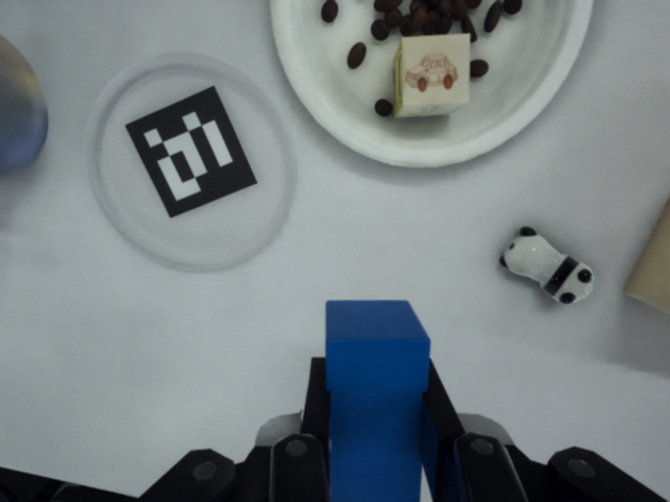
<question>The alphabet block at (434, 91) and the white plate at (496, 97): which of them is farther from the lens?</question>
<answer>the white plate</answer>
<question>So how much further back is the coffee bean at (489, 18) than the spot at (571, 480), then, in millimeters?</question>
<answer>110 mm</answer>
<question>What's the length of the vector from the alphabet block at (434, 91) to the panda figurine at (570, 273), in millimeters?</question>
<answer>125 mm</answer>
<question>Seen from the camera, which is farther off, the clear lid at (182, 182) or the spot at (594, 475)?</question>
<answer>the clear lid at (182, 182)</answer>
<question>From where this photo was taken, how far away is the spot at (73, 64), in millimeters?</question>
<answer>199 mm</answer>
